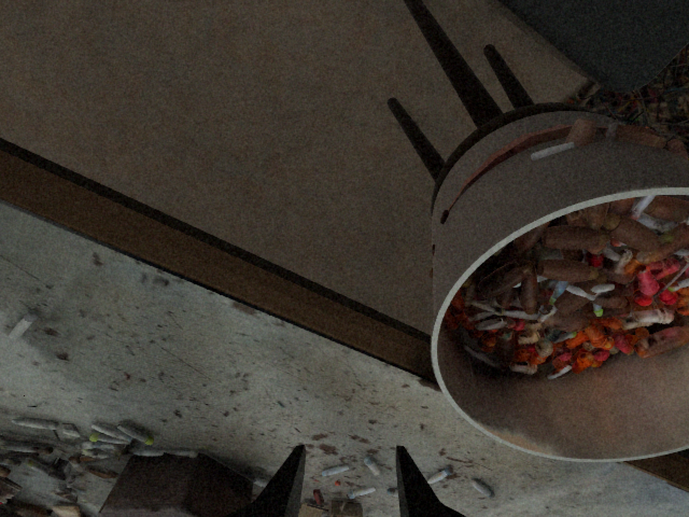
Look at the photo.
the point at <280, 498> observed depth = 4 in
nearer the camera, the point at <537, 209> or the point at <505, 145> = the point at <537, 209>
the point at <547, 320> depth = 11 in
depth order the point at <654, 73> vs the point at <552, 333> - farther = the point at <654, 73>
viewer distance to the point at <561, 304> = 10 in
dist the point at <654, 73> to the point at <547, 320> = 28 in
the point at <280, 498> to the point at <561, 304> straight line = 9 in
